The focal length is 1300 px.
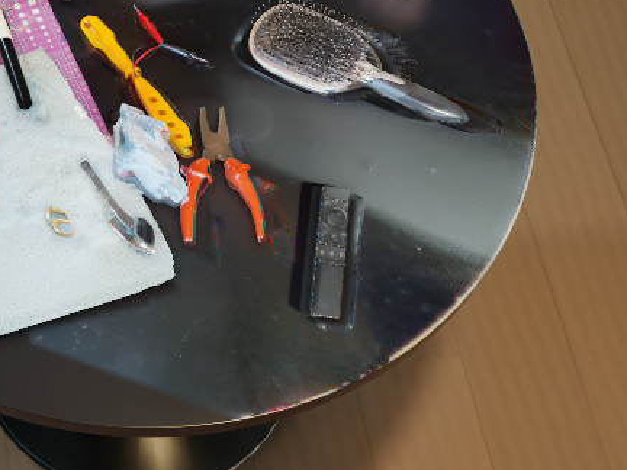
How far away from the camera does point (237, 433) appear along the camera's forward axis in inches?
80.50

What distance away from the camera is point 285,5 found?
1525mm

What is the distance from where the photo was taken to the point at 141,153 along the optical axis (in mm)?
1374

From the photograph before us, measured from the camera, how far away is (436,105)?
1.489 metres

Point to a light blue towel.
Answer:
[95, 263]

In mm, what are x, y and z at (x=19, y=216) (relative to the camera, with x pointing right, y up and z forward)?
(-308, 19, 1352)

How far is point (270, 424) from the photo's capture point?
2.067 meters

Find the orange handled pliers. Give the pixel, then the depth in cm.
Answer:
[202, 176], 140.1 cm

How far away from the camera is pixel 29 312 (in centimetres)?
129.9

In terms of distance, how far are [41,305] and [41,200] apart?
0.122 metres

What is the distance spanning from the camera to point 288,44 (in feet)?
4.929

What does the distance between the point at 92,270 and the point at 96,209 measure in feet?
0.237

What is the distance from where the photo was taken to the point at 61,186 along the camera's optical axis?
1.377 m

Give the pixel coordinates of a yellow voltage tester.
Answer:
(174, 121)

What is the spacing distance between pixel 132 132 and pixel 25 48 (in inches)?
7.69

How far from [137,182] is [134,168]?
0.052 ft

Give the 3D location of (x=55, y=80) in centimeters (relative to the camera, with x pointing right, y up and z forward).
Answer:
(-28.9, 17.3, 145.2)
